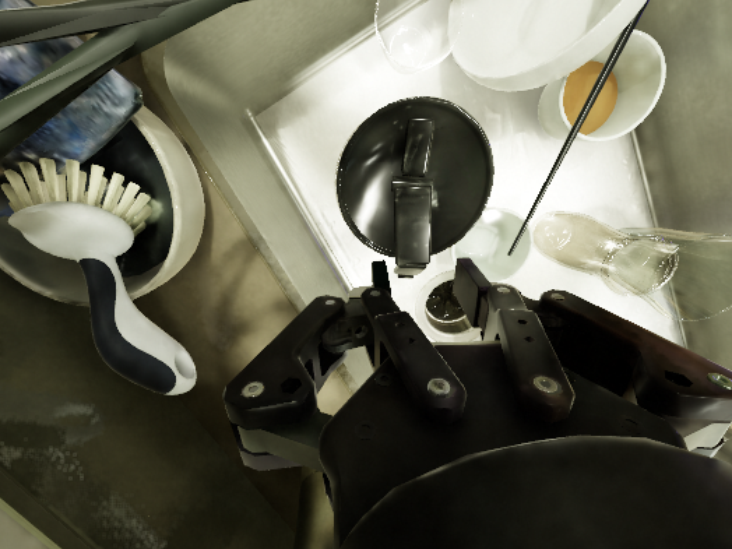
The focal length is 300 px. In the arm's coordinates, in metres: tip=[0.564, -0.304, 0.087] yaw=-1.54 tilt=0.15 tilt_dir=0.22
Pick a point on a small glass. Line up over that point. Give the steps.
Small glass: pixel (422, 4)
Going straight down, the gripper lands at: (411, 260)
Offset right in the picture ≈ 0.025 m
Offset up in the picture ≈ 0.210 m
Picture right, in the arm's axes = (cos(yaw), sin(yaw)) = (cos(-1.54), sin(-1.54)) = (0.031, -1.000)
Picture up, in the arm's axes = (-sin(yaw), cos(yaw)) = (1.000, 0.031)
Move = offset right * picture right + offset up * picture up = 0.025 * (0.031, -1.000) + 0.210 * (1.000, 0.031) = (0.211, -0.018) m
Goal = tip + move = (0.564, -0.304) + (0.211, -0.018) = (0.775, -0.322) m
Distance to move = sqrt(0.211^2 + (-0.018)^2) = 0.212 m
Lined up before the move (within 0.02 m)? 0.212 >= 0.02, so no
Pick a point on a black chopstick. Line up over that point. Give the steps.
Black chopstick: pixel (599, 81)
Going straight down, the gripper lands at: (411, 260)
Offset right in the picture ≈ 0.180 m
Offset up in the picture ≈ 0.130 m
Picture right, in the arm's axes = (cos(yaw), sin(yaw)) = (cos(-1.54), sin(-1.54)) = (0.031, -1.000)
Picture up, in the arm's axes = (-sin(yaw), cos(yaw)) = (1.000, 0.031)
Move = offset right * picture right + offset up * picture up = 0.180 * (0.031, -1.000) + 0.130 * (1.000, 0.031) = (0.136, -0.176) m
Goal = tip + move = (0.564, -0.304) + (0.136, -0.176) = (0.700, -0.480) m
Distance to move = sqrt(0.136^2 + (-0.176)^2) = 0.222 m
Lined up before the move (within 0.02 m)? 0.222 >= 0.02, so no
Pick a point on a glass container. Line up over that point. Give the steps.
Glass container: pixel (636, 274)
Going straight down, the gripper lands at: (411, 260)
Offset right in the picture ≈ 0.208 m
Offset up in the picture ≈ -0.035 m
Picture right, in the arm's axes = (cos(yaw), sin(yaw)) = (cos(-1.54), sin(-1.54)) = (0.031, -1.000)
Picture up, in the arm's axes = (-sin(yaw), cos(yaw)) = (1.000, 0.031)
Move = offset right * picture right + offset up * picture up = 0.208 * (0.031, -1.000) + (-0.035) * (1.000, 0.031) = (-0.029, -0.209) m
Goal = tip + move = (0.564, -0.304) + (-0.029, -0.209) = (0.535, -0.513) m
Distance to move = sqrt((-0.029)^2 + (-0.209)^2) = 0.211 m
Lined up before the move (within 0.02 m)? 0.211 >= 0.02, so no
